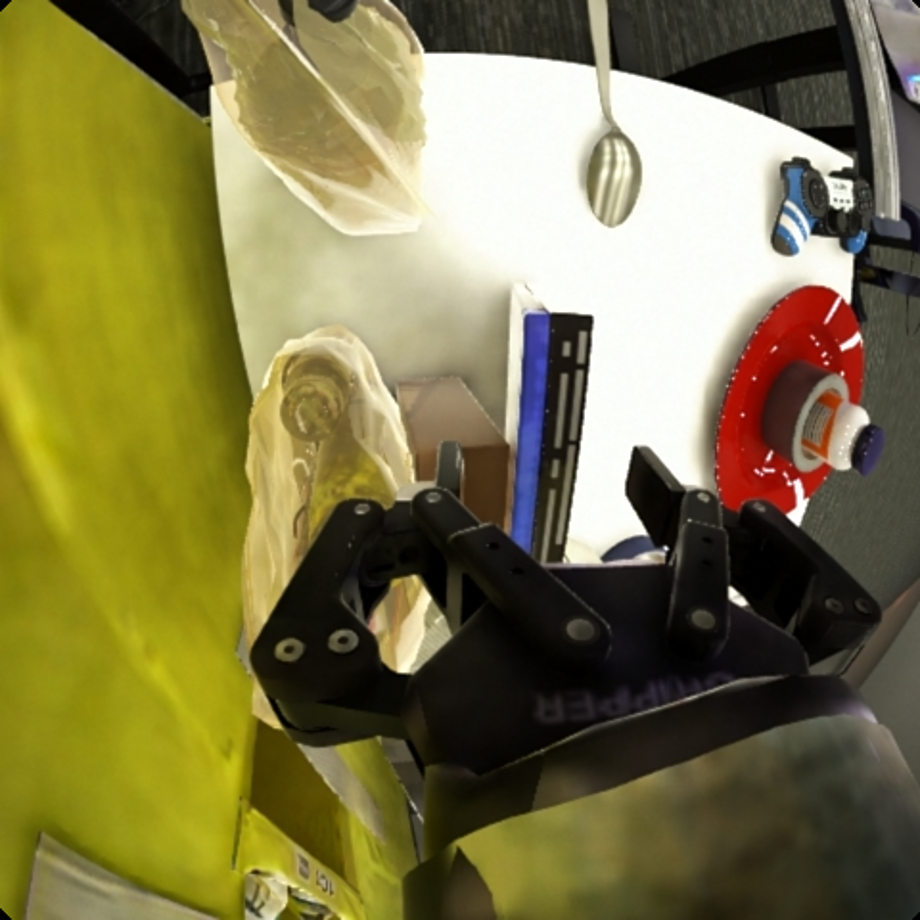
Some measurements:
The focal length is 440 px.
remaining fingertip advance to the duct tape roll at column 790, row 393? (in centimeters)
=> Approx. 17.0 cm.
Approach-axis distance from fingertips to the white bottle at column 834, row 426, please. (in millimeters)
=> 126 mm forward.
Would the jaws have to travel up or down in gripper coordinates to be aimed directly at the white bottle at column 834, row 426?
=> Shift down.
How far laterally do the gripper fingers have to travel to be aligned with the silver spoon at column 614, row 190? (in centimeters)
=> Probably 6.8 cm right.
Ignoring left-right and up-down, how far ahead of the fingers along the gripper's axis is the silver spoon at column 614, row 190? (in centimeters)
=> Roughly 14.3 cm ahead of the tips.
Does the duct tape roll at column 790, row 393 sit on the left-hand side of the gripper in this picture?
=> no
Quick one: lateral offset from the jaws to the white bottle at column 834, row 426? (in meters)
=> 0.299 m right, roughly.
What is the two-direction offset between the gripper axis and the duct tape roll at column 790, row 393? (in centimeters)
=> It's 27.3 cm right and 1.8 cm down.
